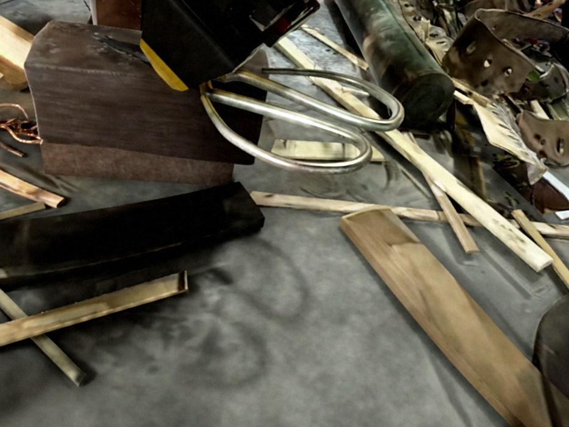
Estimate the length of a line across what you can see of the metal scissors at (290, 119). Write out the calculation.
True size ≈ 10.4 cm
Edges: (207, 113), (396, 128)
Size in pixels = √((396 − 207)² + (128 − 113)²) = 190 px
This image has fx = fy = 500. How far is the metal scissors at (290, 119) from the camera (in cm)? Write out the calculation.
Depth = focal length × true size ÷ size in pixels = 500 × 10.4 ÷ 190 = 27.4 cm
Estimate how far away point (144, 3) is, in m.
0.540
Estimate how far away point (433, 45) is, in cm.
60.4
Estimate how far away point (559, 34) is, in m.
0.617
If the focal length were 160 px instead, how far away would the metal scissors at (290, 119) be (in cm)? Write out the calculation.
Depth = focal length × true size ÷ size in pixels = 160 × 10.4 ÷ 190 = 8.8 cm
